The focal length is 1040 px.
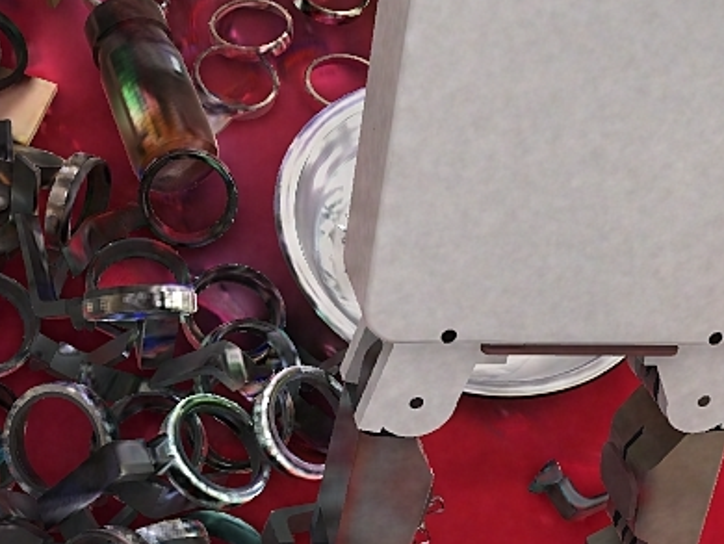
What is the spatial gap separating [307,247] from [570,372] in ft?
0.634

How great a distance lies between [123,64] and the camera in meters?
0.737

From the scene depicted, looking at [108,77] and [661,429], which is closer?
[661,429]

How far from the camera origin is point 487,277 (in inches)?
12.86

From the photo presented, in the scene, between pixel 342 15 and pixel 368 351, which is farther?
pixel 342 15

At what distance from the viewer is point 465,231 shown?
0.317m

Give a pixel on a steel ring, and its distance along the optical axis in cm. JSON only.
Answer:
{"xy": [266, 54], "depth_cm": 82.7}

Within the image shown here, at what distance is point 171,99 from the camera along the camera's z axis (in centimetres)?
71.9

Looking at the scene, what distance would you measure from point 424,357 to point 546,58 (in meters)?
0.104

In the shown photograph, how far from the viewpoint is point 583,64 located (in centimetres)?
29.7

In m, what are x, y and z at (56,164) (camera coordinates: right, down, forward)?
(-0.212, -0.075, 0.720)

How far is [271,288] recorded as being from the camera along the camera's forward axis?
0.686 metres

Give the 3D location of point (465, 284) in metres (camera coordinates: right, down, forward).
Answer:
(0.032, 0.004, 0.326)

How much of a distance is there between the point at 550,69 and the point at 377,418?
12.8 centimetres

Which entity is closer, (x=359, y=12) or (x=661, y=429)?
(x=661, y=429)

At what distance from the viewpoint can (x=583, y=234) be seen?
0.326 metres

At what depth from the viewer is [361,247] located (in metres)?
0.330

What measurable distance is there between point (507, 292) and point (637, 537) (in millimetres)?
135
